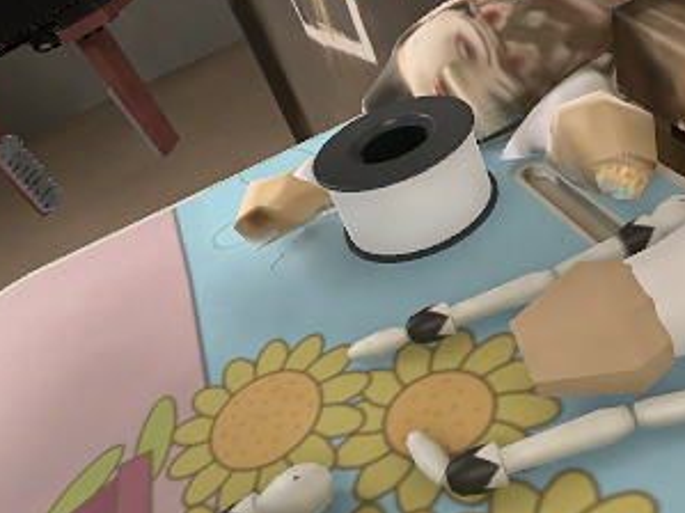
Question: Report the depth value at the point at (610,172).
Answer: The camera is 0.320 metres from the point at (610,172).

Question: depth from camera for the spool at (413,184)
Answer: 0.353 metres, roughly.

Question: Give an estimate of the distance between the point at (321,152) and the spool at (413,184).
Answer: It's about 0.068 metres.

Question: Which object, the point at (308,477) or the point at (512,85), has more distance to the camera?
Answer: The point at (512,85), it's more distant.

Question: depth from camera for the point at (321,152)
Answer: I'd say 0.400 metres.

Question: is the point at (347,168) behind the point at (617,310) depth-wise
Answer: Yes.

